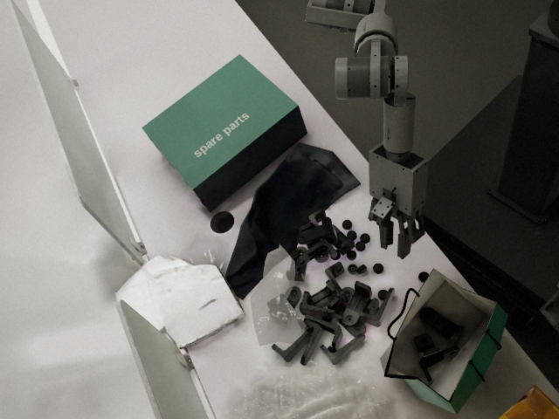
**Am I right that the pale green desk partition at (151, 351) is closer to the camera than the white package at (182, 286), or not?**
yes

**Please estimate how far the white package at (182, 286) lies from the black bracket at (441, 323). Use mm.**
560 mm

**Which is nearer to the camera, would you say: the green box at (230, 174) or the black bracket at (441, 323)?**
the black bracket

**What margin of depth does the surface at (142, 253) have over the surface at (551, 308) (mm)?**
591 mm

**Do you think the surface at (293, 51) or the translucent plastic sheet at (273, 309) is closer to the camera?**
the translucent plastic sheet at (273, 309)

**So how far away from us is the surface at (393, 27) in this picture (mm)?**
924 mm

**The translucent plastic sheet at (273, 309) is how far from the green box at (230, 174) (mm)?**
361 mm

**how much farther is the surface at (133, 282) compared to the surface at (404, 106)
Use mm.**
468 mm

